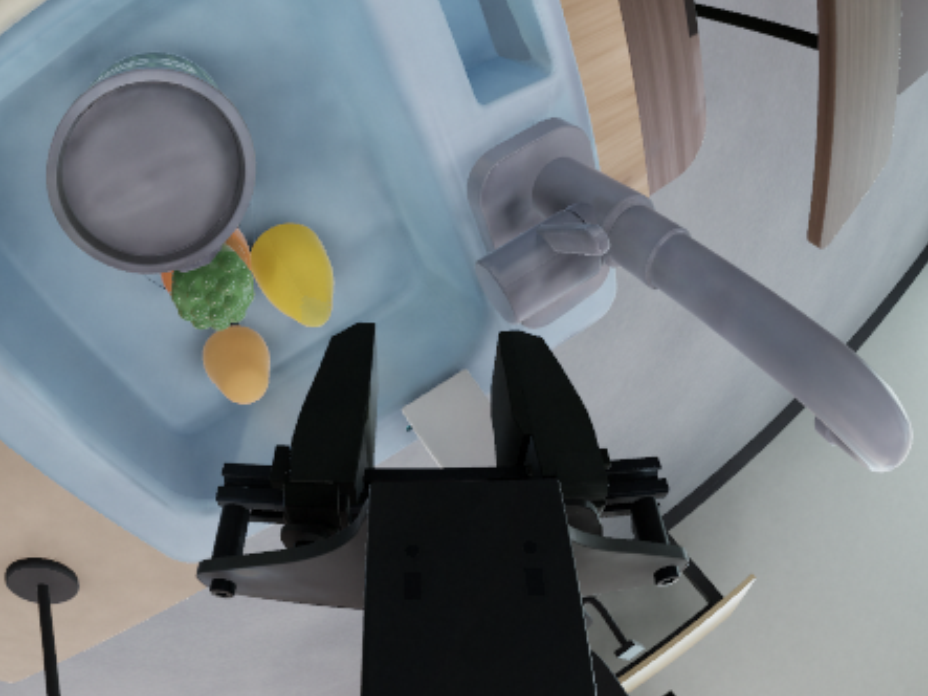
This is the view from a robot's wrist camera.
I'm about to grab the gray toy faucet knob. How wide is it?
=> 2.4 cm
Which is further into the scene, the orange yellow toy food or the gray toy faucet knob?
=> the orange yellow toy food
